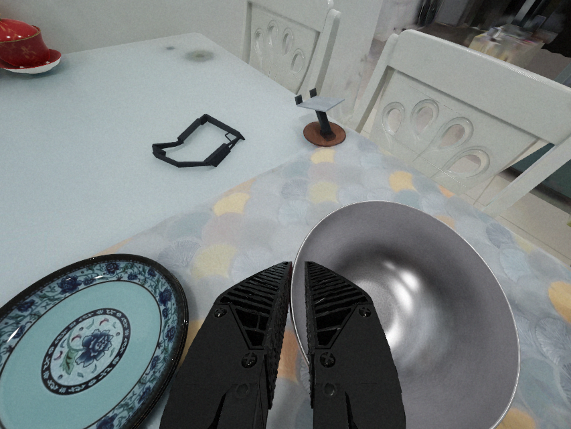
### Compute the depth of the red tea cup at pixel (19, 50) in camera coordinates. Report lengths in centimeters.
51.8 centimeters from the camera.

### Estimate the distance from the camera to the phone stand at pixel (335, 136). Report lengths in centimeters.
42.3 centimeters from the camera.

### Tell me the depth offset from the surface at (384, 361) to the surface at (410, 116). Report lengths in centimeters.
Close to 36.9 centimeters.

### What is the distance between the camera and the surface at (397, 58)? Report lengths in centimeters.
I'd estimate 40.4 centimeters.

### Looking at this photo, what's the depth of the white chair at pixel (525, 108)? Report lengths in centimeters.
I'd say 28.9 centimeters.

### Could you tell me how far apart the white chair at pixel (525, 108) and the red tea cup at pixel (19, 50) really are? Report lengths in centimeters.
~98.5 centimeters

